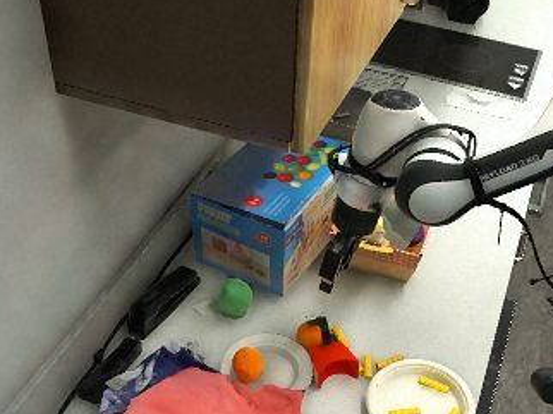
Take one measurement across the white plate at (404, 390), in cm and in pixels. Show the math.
Physical span ≈ 17.8 cm
Edges: (366, 403), (473, 403)
Span in pixels = 473 - 366 = 107 px
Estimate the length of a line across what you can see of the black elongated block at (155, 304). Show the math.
Physical span ≈ 16.1 cm
Edges: (127, 333), (190, 269)
Span in pixels = √((190 - 127)² + (333 - 269)²) = 90 px
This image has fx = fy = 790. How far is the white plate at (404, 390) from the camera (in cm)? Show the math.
Depth = focal length · physical span / span in pixels = 790 · 17.8 / 107 = 131.4 cm
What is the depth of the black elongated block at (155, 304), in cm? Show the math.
Depth = focal length · physical span / span in pixels = 790 · 16.1 / 90 = 141.3 cm
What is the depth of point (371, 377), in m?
1.347
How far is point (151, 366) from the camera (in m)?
1.264
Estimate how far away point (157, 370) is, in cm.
127.2
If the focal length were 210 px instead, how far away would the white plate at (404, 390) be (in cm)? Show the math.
Depth = focal length · physical span / span in pixels = 210 · 17.8 / 107 = 34.9 cm
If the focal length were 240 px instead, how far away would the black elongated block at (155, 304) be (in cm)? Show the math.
Depth = focal length · physical span / span in pixels = 240 · 16.1 / 90 = 42.9 cm
